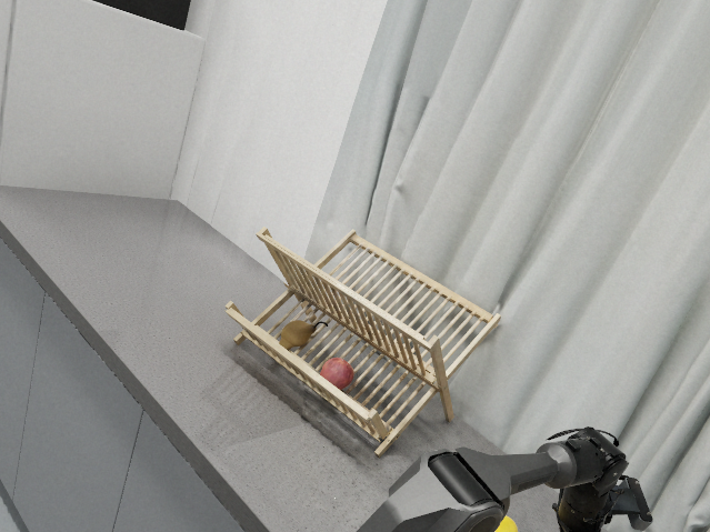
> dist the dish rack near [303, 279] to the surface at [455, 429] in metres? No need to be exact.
Going straight from the dish rack near [303, 279] to the surface at [455, 429] covers 0.5 m.
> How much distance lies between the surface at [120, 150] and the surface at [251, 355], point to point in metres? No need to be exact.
Taking depth into account, the surface at [120, 150] and the surface at [251, 355] are 0.9 m apart.
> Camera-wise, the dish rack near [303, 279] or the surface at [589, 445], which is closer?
Of the dish rack near [303, 279] and the surface at [589, 445], nearest the camera position is the surface at [589, 445].
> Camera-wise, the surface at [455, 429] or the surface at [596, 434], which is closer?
Of the surface at [455, 429] and the surface at [596, 434], the camera is closer to the surface at [596, 434].
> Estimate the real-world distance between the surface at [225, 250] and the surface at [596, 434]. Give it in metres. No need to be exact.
A string stretched from the surface at [225, 250] to the surface at [596, 434] would measure 1.3 m.
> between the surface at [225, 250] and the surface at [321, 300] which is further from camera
Of the surface at [225, 250] and the surface at [321, 300], the more distant from the viewpoint is the surface at [225, 250].
